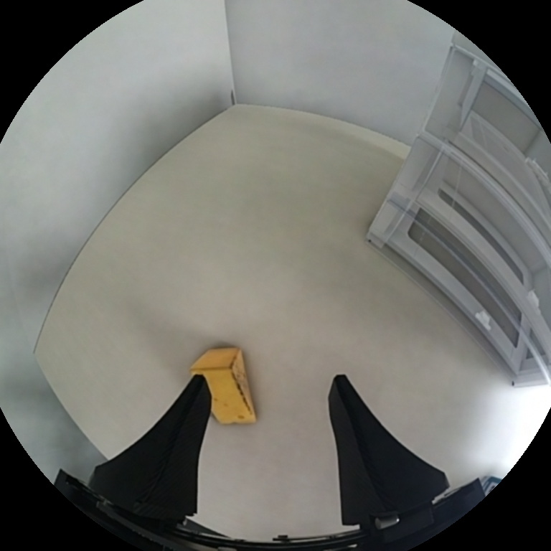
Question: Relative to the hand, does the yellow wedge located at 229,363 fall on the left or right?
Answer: left

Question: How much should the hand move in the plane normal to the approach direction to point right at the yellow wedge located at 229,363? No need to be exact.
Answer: 3 cm to the left, 3 cm down

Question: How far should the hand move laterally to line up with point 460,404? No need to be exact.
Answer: 22 cm to the right

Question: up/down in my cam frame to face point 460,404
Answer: down

